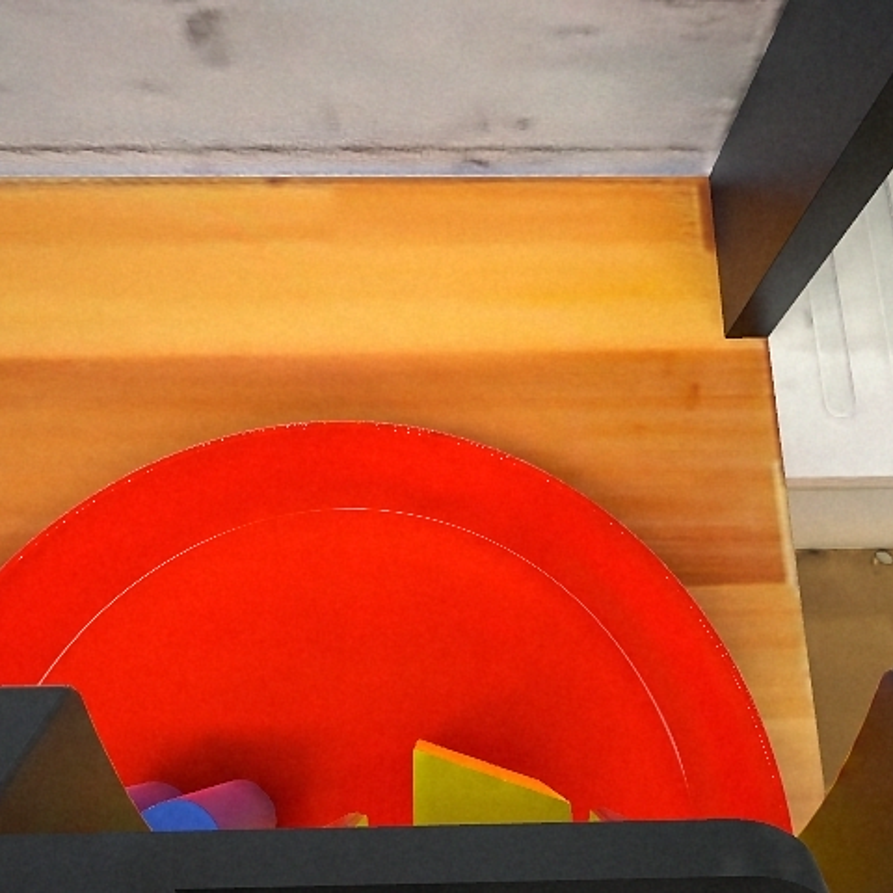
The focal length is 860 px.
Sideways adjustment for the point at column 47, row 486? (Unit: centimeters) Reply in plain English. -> The off-center distance of the point at column 47, row 486 from the gripper centerline is 10.2 cm left.
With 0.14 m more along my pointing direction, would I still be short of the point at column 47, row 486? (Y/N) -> N
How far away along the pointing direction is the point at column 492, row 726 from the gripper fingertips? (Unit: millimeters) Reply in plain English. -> The point at column 492, row 726 lies ahead of the gripper tips, along the gripper axis, by 35 mm.
